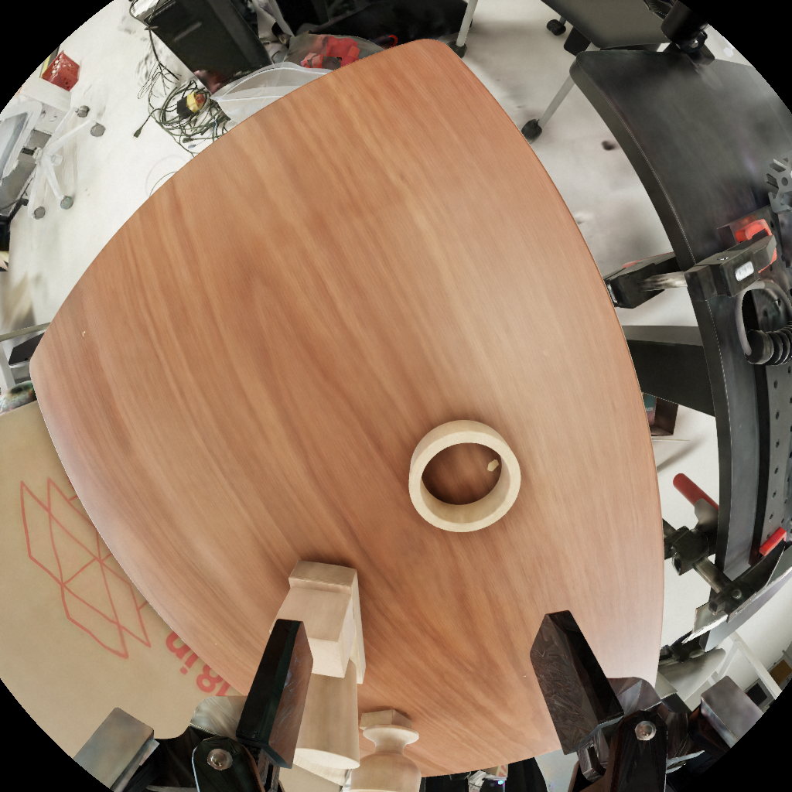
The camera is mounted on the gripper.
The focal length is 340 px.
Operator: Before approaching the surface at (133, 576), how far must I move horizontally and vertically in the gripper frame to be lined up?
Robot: The alignment correction needed for the surface at (133, 576) in the tool frame is 20.1cm to the left and 8.3cm down.
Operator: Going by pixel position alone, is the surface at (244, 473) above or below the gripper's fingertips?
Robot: The surface at (244, 473) appears above the gripper's fingertips in the 2D image.
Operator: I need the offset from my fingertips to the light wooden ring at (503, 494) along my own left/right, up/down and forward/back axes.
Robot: Approximately 3.2cm to the right, 2.1cm up and 4.4cm forward.
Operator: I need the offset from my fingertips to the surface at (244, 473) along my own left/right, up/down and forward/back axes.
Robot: Approximately 7.6cm to the left, 1.9cm up and 6.4cm forward.
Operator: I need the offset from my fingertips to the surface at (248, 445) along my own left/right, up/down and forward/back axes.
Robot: Approximately 7.2cm to the left, 3.3cm up and 6.4cm forward.
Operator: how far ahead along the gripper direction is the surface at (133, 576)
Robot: Around 7.3cm to go.
